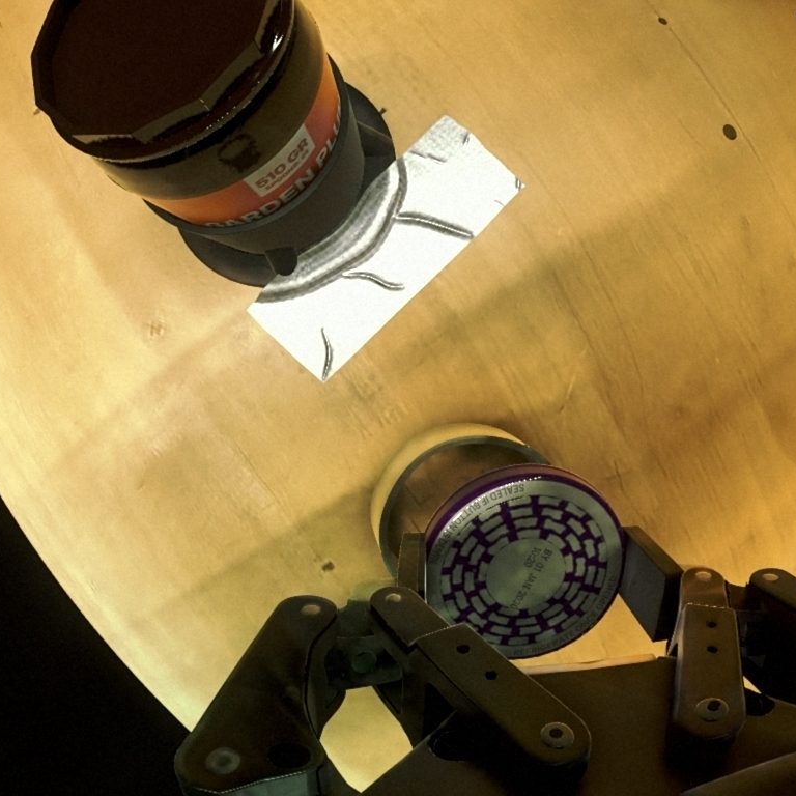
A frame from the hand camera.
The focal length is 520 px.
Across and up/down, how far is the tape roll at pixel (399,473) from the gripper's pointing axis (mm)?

To center the tape roll at pixel (399,473) on the tool axis, the gripper moves 41 millimeters to the left and 13 millimeters up.

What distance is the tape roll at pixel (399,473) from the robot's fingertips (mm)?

The tape roll at pixel (399,473) is located 64 millimeters from the end effector's fingertips.

